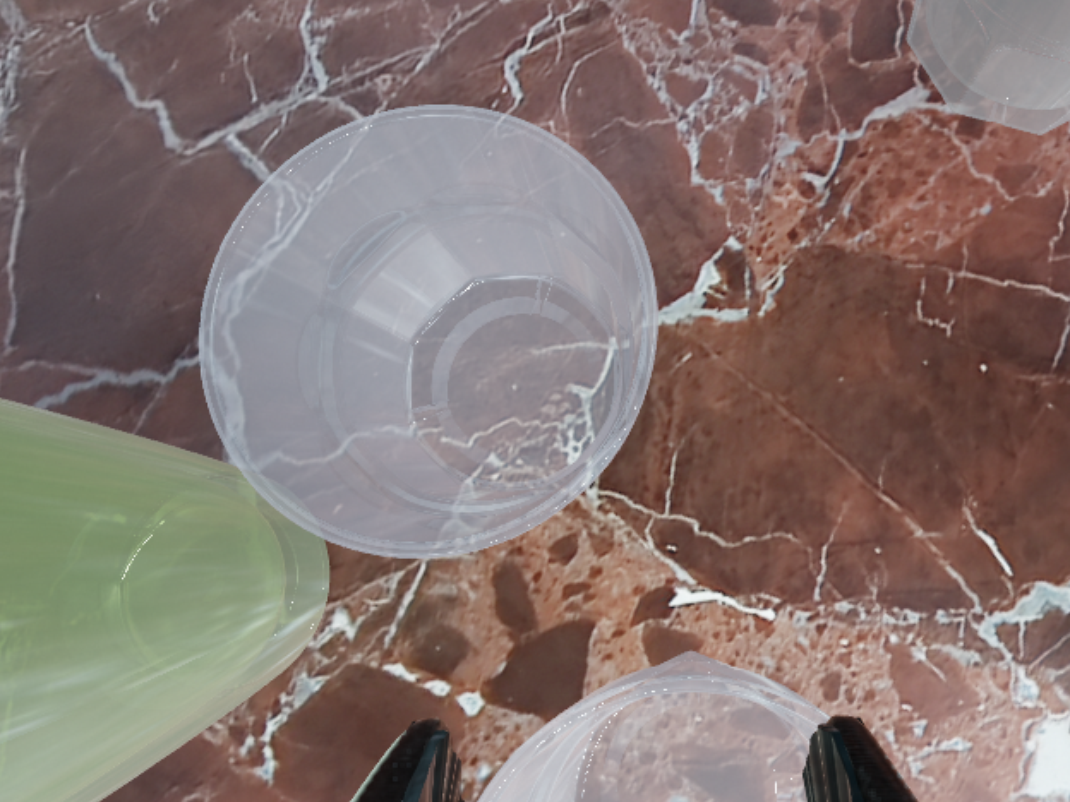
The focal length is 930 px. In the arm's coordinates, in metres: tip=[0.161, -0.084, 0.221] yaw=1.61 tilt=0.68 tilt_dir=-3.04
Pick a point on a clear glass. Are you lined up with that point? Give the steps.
Clear glass: at (511, 335)
Going straight down, the gripper lands at: (677, 612)
Gap right in the picture: about -0.043 m
Gap up in the picture: about 0.074 m
Picture right, in the arm's axes = (cos(yaw), sin(yaw)) = (cos(1.61), sin(1.61)) = (-0.039, 0.999)
Picture up, in the arm's axes = (-sin(yaw), cos(yaw)) = (-0.999, -0.039)
Move = gap right * picture right + gap up * picture up = -0.043 * (-0.039, 0.999) + 0.074 * (-0.999, -0.039) = (-0.072, -0.046) m
New position = tip + move = (0.161, -0.084) + (-0.072, -0.046) = (0.089, -0.130) m
Distance to move = sqrt((-0.072)^2 + (-0.046)^2) = 0.085 m
Lined up (within 0.02 m)? 0.085 >= 0.02, so no
